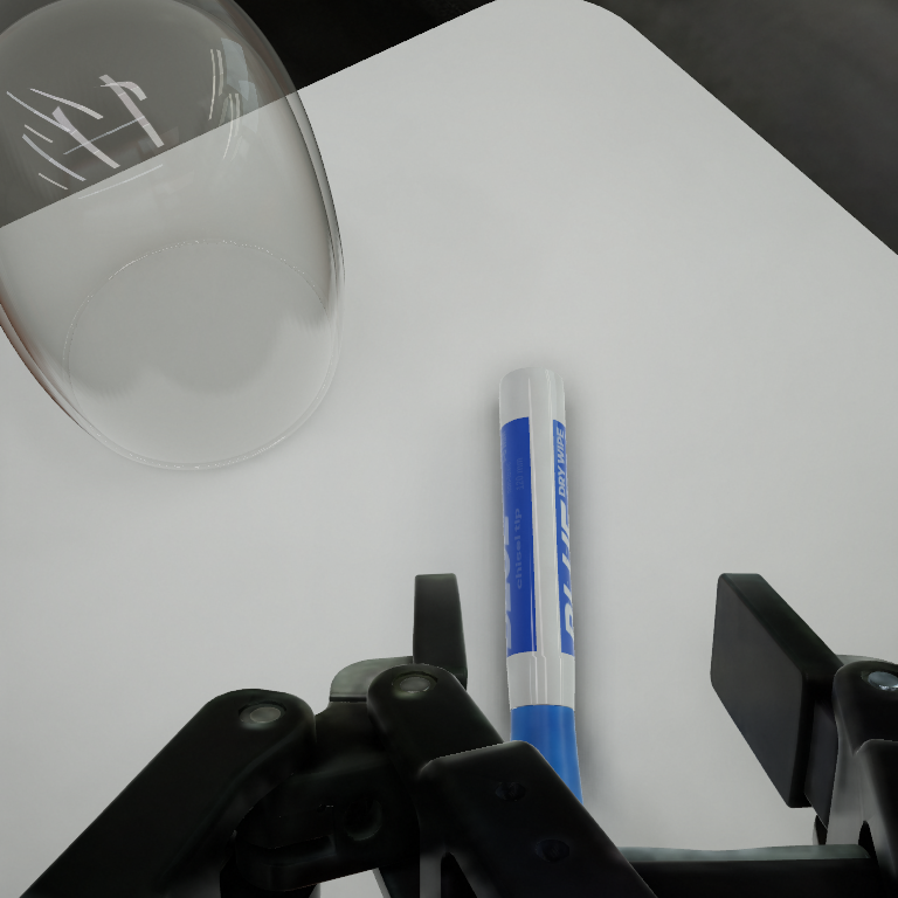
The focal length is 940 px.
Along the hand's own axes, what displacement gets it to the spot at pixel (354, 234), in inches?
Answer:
1.9 in left, 2.4 in up and 6.2 in forward
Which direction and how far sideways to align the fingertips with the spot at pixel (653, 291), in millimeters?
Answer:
47 mm right
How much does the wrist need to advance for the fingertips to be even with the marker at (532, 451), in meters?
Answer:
0.088 m
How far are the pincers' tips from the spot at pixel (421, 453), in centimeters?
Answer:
11.0 cm
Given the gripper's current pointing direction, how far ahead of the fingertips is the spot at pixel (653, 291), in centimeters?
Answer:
14.5 cm
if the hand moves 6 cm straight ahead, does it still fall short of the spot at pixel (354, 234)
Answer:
yes
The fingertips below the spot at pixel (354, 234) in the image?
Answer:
yes
